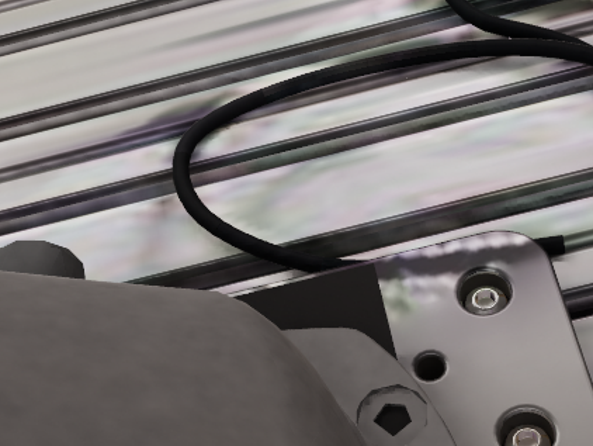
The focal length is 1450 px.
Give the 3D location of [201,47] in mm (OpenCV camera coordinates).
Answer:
(-32, -59, 492)

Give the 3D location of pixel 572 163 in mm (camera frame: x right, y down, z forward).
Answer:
(82, -18, 434)

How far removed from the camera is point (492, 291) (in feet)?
1.305

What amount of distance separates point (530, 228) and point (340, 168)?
0.063m

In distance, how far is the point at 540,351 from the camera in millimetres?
380

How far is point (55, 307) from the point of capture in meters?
0.273

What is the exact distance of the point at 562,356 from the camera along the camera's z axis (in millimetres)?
377

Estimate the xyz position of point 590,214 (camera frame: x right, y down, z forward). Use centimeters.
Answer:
(8.5, -0.2, 42.2)

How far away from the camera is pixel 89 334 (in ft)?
0.885

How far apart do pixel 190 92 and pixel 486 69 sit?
0.102 meters

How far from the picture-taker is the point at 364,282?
1.197ft

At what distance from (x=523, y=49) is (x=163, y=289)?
19.7 centimetres

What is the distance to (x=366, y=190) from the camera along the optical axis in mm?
442

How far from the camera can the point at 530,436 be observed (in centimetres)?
37.2

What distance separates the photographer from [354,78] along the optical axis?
0.471 m

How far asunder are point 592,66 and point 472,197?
6.2 centimetres
